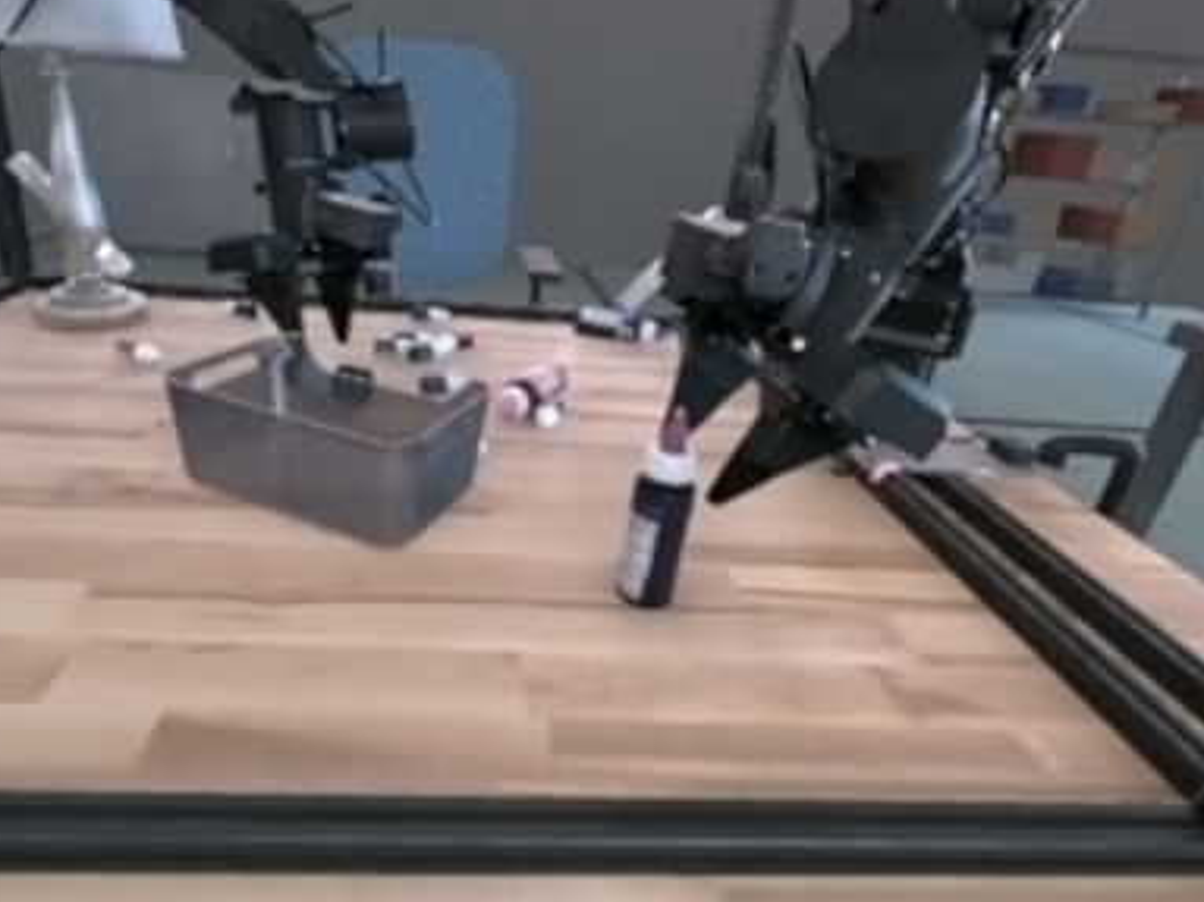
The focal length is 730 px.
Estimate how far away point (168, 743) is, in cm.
31.1
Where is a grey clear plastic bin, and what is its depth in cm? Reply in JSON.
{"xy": [293, 457], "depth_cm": 44.6}
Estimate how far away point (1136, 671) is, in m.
0.407
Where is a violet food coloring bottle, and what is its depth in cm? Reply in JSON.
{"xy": [658, 523], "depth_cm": 39.5}
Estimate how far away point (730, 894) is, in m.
0.270
